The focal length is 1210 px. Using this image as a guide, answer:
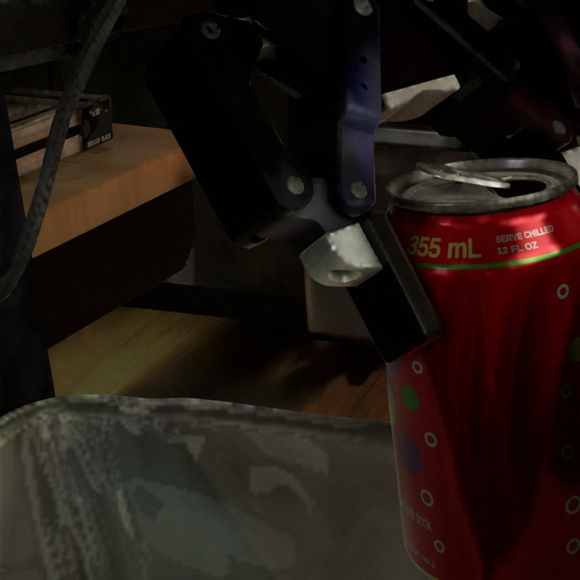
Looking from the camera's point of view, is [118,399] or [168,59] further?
[118,399]

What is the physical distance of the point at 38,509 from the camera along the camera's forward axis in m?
0.647

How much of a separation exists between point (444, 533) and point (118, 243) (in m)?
0.661

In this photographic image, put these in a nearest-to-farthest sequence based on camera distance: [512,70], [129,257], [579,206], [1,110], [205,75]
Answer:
[205,75] < [579,206] < [512,70] < [1,110] < [129,257]

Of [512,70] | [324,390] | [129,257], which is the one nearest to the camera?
[512,70]

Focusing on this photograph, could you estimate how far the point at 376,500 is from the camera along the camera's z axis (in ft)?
1.991

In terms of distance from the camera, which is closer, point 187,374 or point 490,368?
point 490,368

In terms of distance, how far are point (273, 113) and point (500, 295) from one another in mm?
1936

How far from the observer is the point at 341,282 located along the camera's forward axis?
0.330 meters

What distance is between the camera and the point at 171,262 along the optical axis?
104.6 cm

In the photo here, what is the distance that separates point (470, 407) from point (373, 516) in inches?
11.38

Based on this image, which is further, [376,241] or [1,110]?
[1,110]

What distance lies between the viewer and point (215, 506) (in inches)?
25.22

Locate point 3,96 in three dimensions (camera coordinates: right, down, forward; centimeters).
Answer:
(-15.0, -10.1, 63.4)

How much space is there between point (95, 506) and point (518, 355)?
0.393 metres

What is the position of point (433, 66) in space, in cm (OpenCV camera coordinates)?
(4.3, -6.6, 35.8)

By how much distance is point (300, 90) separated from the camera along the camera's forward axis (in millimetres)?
346

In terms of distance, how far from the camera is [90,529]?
2.195ft

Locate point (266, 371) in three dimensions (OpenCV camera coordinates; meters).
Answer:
(-0.045, 0.154, 2.287)

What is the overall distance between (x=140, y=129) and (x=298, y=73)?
73.5cm

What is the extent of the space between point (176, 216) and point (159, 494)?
1.401ft

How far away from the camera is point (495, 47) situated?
0.362m

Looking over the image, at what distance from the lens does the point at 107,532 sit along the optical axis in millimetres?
672
